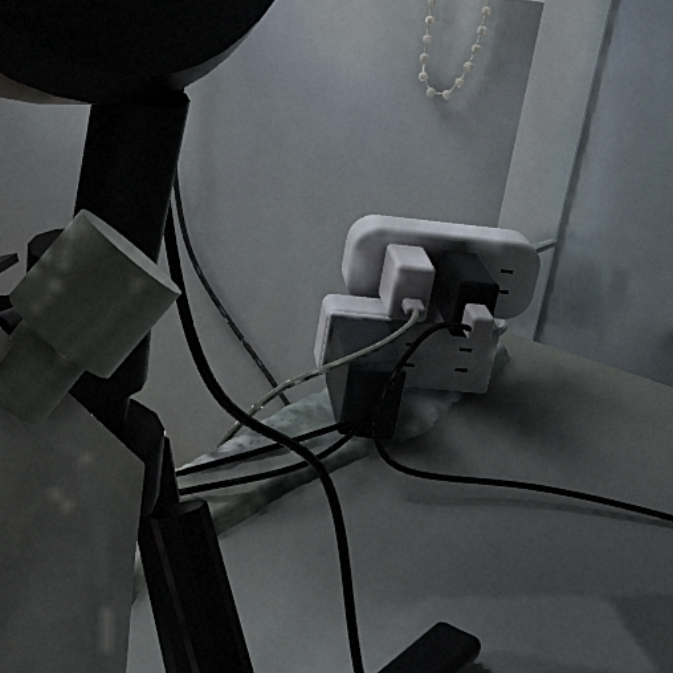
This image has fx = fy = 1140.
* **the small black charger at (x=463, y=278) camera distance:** 613 millimetres
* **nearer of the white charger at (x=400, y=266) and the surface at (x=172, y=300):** the surface at (x=172, y=300)
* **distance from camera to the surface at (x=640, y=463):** 624 millimetres
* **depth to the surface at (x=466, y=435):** 624 millimetres
